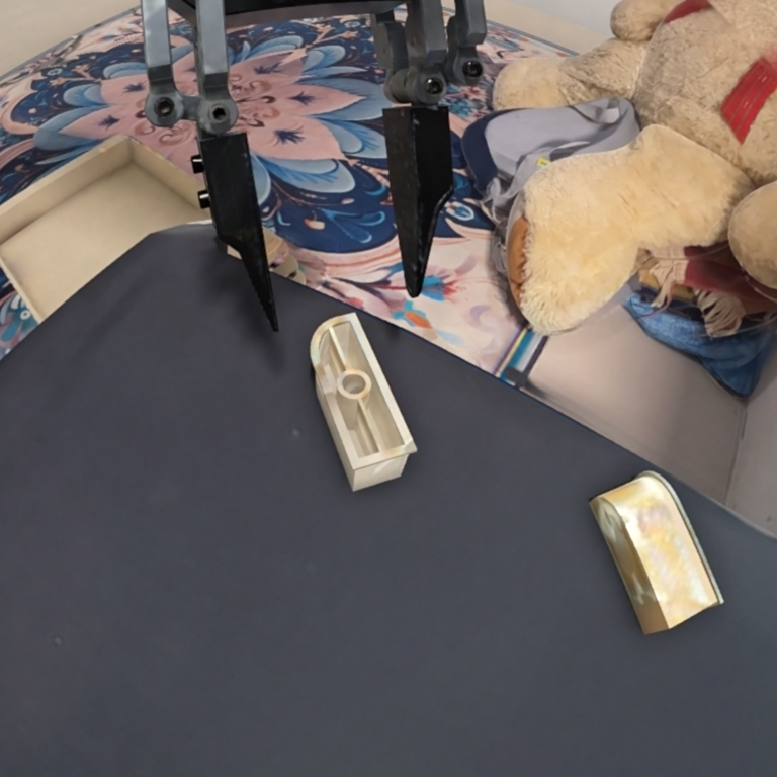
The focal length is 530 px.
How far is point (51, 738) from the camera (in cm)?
12.4
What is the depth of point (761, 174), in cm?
55.0
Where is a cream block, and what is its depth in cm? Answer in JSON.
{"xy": [353, 383], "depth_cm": 17.9}
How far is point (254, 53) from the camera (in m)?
1.135
